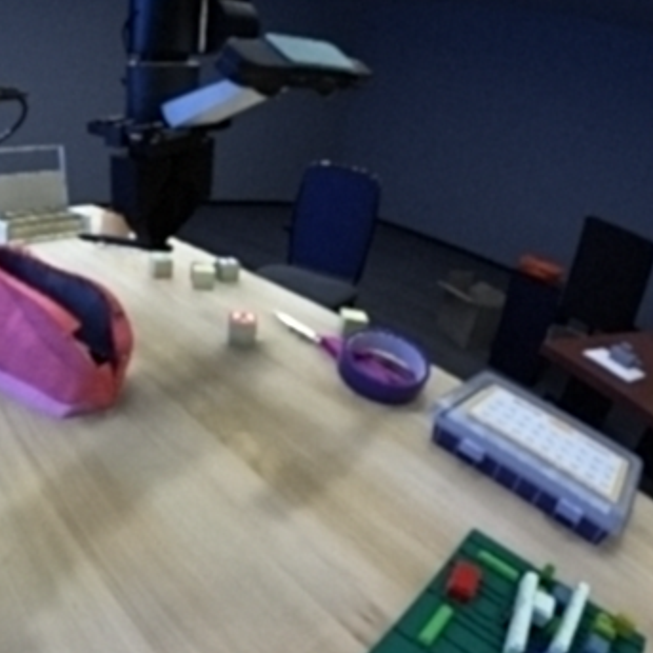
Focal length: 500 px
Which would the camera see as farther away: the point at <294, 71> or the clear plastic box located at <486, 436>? The clear plastic box located at <486, 436>
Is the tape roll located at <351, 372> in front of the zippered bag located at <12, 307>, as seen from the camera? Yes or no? No
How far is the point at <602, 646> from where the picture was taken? Approximately 23.2cm
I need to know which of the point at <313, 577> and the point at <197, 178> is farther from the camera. The point at <197, 178>
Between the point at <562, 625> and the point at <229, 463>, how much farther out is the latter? Approximately 10.4cm
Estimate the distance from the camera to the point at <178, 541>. Approximately 26.3cm
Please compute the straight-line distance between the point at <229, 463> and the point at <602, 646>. Approximately 28.4cm
